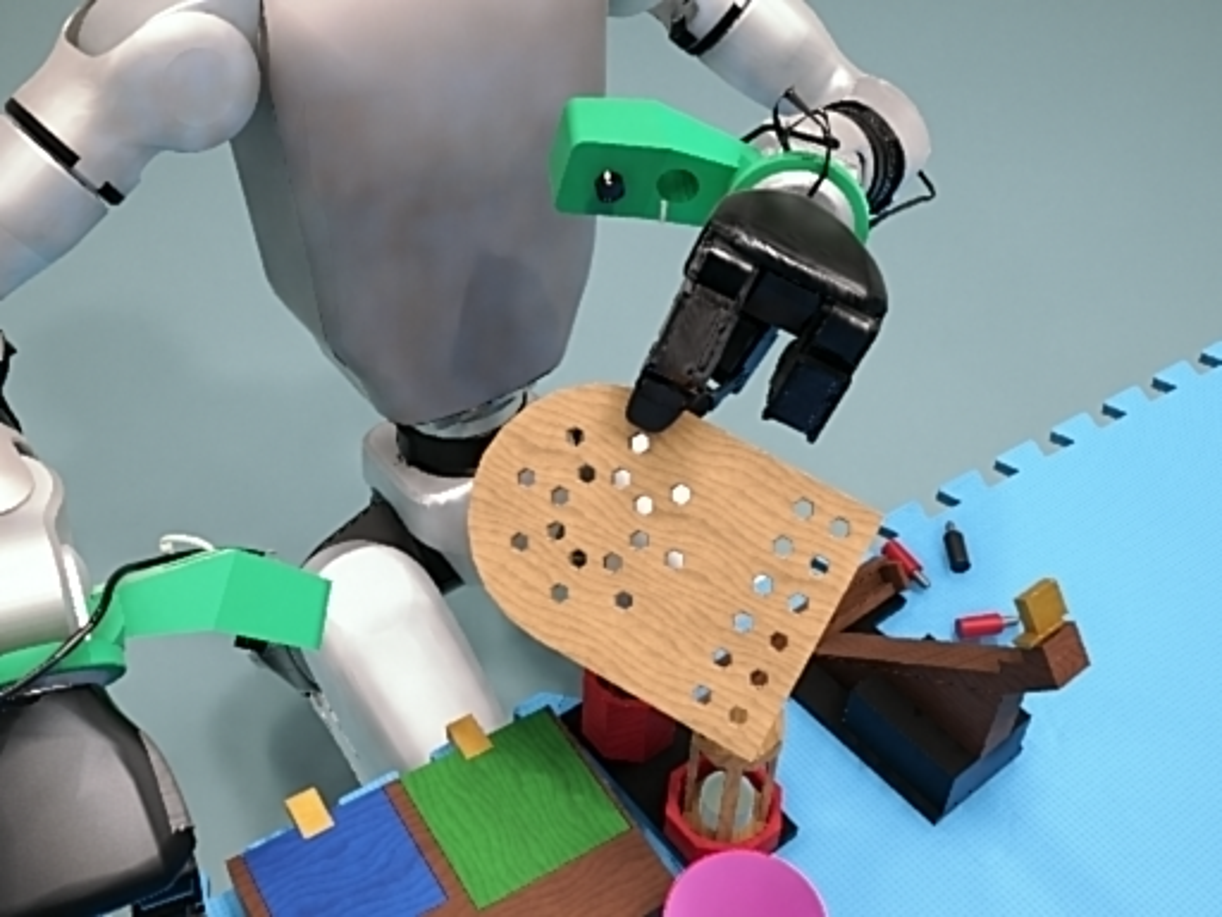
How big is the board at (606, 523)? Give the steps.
Actual size ≈ 17.4 cm
Opposite edges: (482, 456), (818, 639)
Apparent size = √((818 - 482)² + (639 - 456)²) = 383 px
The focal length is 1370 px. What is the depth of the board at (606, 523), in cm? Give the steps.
Depth = focal length × actual size / apparent size = 1370 × 17.4 / 383 = 62.2 cm
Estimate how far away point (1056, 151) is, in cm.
195.1
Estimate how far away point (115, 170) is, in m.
0.65
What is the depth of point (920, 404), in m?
1.55
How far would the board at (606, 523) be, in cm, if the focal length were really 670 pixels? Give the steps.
Depth = focal length × actual size / apparent size = 670 × 17.4 / 383 = 30.4 cm
